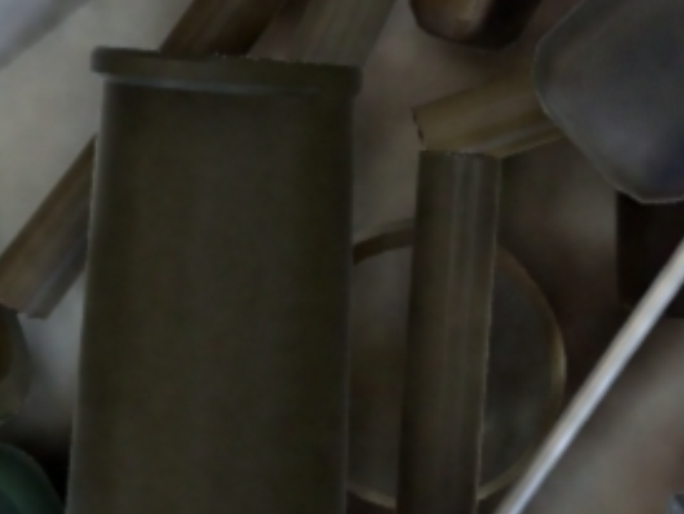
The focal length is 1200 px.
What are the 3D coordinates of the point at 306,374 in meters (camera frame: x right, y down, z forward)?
(-0.006, 0.018, 0.192)

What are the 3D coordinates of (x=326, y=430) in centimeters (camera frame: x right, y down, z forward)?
(-0.2, 2.8, 19.8)

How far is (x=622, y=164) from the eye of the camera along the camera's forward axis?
192mm

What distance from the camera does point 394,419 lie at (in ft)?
0.747

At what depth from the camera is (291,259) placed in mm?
188

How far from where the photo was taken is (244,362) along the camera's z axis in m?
0.186

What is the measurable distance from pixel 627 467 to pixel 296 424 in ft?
0.287

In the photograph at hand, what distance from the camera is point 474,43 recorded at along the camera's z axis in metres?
0.216

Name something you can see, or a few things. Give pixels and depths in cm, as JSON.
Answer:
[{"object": "dark olive-brown bar", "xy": [439, 209], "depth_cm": 20.9}]

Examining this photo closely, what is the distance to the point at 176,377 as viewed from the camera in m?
0.186

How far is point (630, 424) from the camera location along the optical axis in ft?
0.811

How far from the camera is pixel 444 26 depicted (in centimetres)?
21.4
